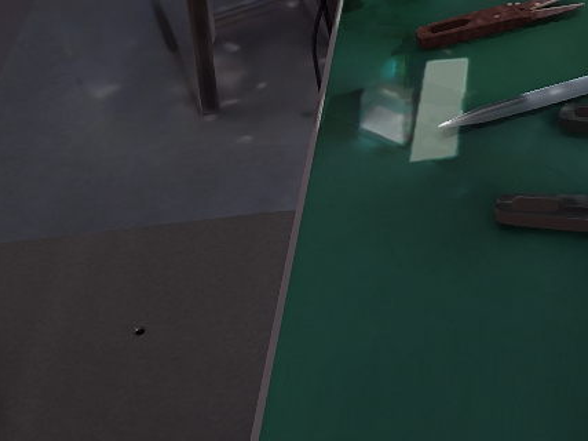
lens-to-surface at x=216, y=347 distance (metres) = 1.26
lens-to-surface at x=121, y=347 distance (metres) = 1.29
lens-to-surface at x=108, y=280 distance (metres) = 1.38
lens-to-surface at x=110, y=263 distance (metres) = 1.40
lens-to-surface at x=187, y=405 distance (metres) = 1.21
